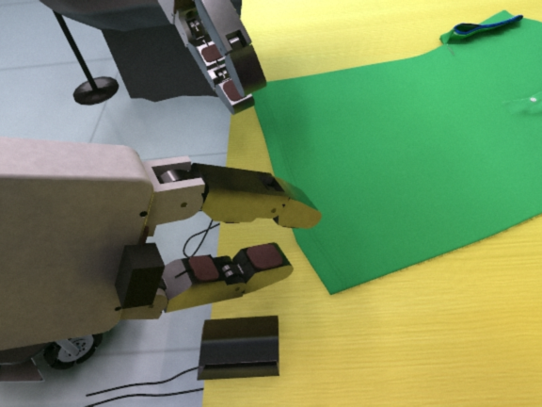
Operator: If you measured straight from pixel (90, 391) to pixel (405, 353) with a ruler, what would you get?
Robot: 1.06 metres
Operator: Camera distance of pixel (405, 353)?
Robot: 0.44 metres
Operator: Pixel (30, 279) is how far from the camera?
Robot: 0.29 metres
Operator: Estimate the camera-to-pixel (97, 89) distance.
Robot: 2.14 metres
